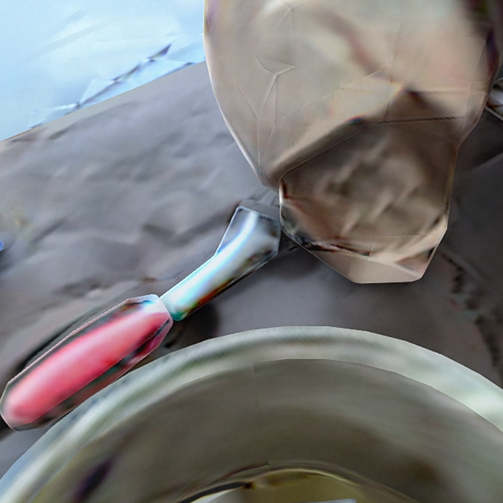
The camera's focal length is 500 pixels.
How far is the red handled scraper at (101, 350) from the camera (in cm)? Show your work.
True size: about 14.8 cm
Edge pixels: (6, 422), (276, 219)
Size in the image = sqrt((276 - 6)^2 + (422 - 219)^2) = 338 px
Distance from the camera = focal length * true size / size in the image = 500 * 14.8 / 338 = 21.9 cm
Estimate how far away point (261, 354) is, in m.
0.088
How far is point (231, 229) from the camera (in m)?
0.253
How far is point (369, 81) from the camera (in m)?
0.210
